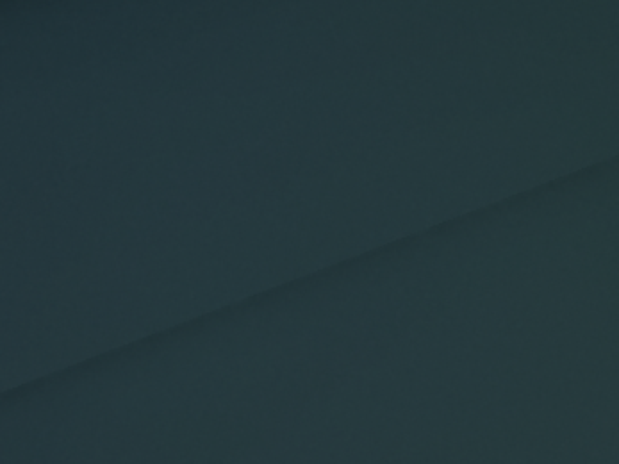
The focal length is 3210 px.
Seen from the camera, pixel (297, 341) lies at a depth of 0.31 m.
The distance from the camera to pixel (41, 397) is 0.30 m.
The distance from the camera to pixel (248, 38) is 0.29 m.
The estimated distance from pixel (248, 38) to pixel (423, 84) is 0.02 m.
